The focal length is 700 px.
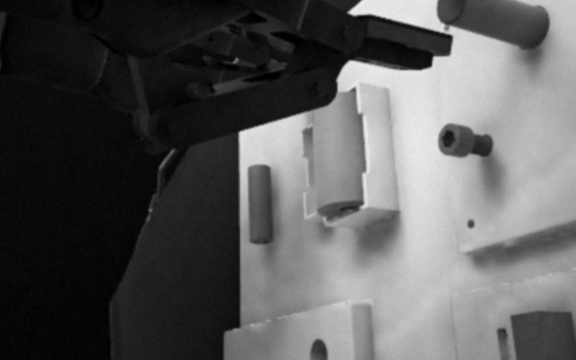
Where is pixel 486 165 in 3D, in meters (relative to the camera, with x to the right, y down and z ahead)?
(0.080, -0.006, 0.279)

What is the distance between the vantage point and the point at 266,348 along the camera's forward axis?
16.21 inches

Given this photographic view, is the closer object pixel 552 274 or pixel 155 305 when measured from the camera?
pixel 552 274

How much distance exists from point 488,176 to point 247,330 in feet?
0.699

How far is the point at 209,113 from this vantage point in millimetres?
198

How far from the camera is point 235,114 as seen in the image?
202 mm

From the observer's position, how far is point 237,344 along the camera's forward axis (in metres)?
0.446

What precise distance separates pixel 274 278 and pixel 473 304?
0.606ft

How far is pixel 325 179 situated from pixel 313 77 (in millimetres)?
131

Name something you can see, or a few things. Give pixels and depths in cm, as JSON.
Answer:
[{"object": "grey peg", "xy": [513, 22], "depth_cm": 25.1}, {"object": "thin grey rod", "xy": [262, 230], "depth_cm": 44.2}, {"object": "grey rectangular block", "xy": [542, 337], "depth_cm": 22.5}, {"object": "small grey stepped cylinder", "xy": [479, 144], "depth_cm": 27.4}, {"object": "thick grey cylinder", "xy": [335, 190], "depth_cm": 33.4}]

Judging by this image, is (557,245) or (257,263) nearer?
(557,245)

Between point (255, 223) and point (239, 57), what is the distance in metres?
0.112

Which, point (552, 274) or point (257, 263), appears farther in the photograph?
point (257, 263)

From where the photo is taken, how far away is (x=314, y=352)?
370 mm

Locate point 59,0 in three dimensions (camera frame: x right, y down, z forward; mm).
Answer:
(-56, -44, 170)

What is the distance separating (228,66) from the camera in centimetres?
40.8

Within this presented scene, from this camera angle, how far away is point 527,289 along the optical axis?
0.832ft

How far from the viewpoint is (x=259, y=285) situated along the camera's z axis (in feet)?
1.505
